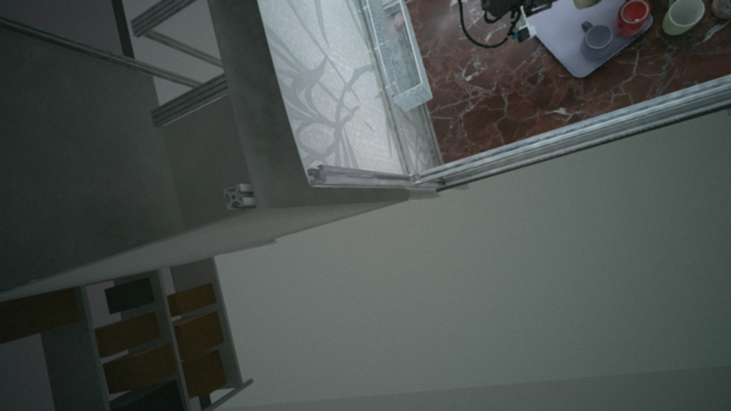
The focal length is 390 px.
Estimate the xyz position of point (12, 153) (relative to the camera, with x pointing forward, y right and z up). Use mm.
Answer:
(1458, -1329, 198)

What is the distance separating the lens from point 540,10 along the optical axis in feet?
3.78

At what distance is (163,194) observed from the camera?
2011 millimetres

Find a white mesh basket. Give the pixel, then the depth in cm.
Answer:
[382, 49], 122.7 cm

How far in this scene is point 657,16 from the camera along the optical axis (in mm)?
1207

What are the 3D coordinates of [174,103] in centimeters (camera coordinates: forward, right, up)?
(200.6, -98.9, 53.1)

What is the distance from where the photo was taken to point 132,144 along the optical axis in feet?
6.32

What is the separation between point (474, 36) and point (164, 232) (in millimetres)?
1693

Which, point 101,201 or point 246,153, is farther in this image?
point 101,201

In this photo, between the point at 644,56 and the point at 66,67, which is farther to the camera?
the point at 66,67

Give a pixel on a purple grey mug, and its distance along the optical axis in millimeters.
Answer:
(590, 46), 1202 millimeters

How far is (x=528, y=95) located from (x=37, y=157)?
1.89 meters

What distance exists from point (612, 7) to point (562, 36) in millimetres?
159

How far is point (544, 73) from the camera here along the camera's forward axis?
133.5 cm

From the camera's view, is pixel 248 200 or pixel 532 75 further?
pixel 532 75

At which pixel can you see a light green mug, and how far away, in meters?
(684,11), 1.159 meters

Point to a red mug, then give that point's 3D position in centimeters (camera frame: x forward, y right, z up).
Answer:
[632, 20], at (116.1, 80.2, 55.6)

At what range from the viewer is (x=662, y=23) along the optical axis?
120.4 cm

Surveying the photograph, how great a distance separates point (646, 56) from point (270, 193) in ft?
4.10

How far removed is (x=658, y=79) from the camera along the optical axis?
121.1 centimetres

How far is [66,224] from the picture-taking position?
155.9cm
